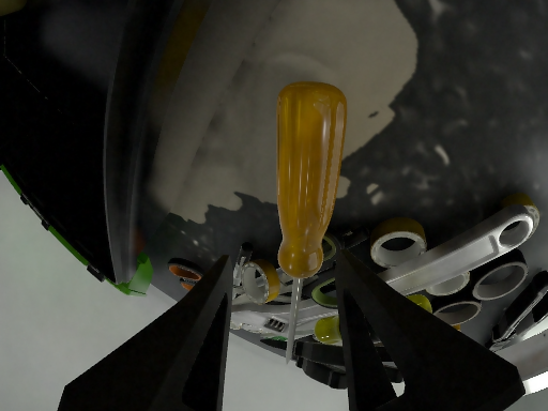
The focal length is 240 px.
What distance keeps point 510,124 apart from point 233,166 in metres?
0.156

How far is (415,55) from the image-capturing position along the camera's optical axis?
0.239 feet

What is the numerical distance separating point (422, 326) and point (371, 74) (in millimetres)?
94

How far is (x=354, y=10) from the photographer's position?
0.228ft

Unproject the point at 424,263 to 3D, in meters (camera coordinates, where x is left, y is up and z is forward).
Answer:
(-0.086, -0.033, 0.115)

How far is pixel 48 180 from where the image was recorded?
12.6 centimetres

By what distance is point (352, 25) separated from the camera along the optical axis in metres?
0.074

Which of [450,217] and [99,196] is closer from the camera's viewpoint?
[450,217]

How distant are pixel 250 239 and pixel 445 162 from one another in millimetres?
141

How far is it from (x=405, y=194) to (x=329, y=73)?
74 mm

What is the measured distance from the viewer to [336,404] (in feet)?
1.241

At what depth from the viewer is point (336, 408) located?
371 millimetres

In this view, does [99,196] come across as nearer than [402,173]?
No

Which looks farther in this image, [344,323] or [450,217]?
[450,217]

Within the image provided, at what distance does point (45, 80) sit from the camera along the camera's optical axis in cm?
13.3

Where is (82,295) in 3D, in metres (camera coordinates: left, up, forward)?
(0.303, -0.143, 0.274)

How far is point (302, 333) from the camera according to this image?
0.229 m

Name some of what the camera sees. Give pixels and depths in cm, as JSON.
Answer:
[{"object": "silver adjustable wrench", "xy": [470, 246], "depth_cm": 9.8}, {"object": "orange handled screwdriver", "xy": [304, 149], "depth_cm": 8.7}, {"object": "small tape roll", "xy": [381, 258], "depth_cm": 13.7}]
